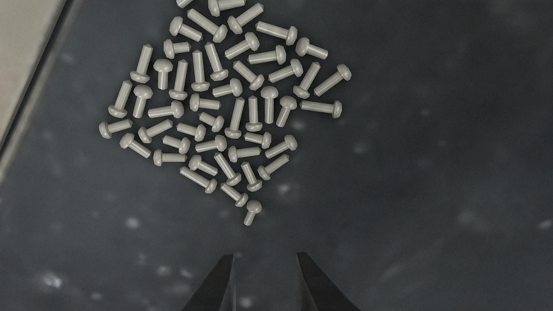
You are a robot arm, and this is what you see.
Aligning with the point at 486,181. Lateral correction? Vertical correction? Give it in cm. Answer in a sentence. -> To aim the arm at the point at 486,181, jog it 6.8 cm to the right and 1.8 cm up.
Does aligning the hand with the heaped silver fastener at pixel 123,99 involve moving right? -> nope
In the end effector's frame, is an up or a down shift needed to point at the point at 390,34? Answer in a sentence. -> In the gripper's own frame, pointing straight at the point at 390,34 requires the gripper to move up.
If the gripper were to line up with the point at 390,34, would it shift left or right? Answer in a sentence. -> In this image, the point at 390,34 sits on the gripper's right.
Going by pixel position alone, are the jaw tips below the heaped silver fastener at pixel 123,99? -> Yep.
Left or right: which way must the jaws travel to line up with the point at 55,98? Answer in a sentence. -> In the photo, the point at 55,98 is found to the left of the gripper.
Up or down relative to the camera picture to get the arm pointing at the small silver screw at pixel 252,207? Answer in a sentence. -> Judging by the wrist camera, the tool tip reaches alignment with the small silver screw at pixel 252,207 by moving up.
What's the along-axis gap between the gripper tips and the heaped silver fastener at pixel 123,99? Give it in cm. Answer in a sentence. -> Counting only the direction the gripper points, the heaped silver fastener at pixel 123,99 is ahead of the jaw tips by 1.2 cm.
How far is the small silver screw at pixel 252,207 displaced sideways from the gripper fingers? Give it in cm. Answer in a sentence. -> Measured left/right from the fingertips, the small silver screw at pixel 252,207 sits 0.3 cm to the left.
